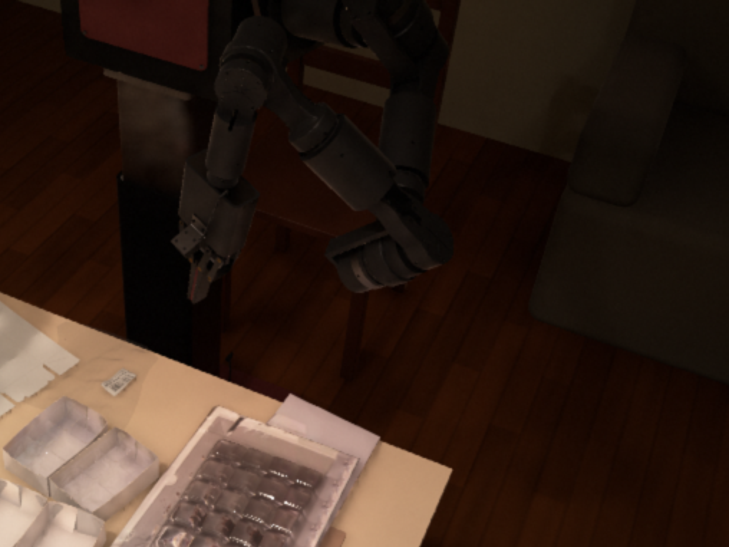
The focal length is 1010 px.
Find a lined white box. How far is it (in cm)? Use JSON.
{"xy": [39, 481], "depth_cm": 134.0}
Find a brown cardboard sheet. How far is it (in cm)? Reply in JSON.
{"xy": [335, 540], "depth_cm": 132.7}
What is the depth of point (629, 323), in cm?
262.1
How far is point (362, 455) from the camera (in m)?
1.42
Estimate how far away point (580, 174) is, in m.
2.43
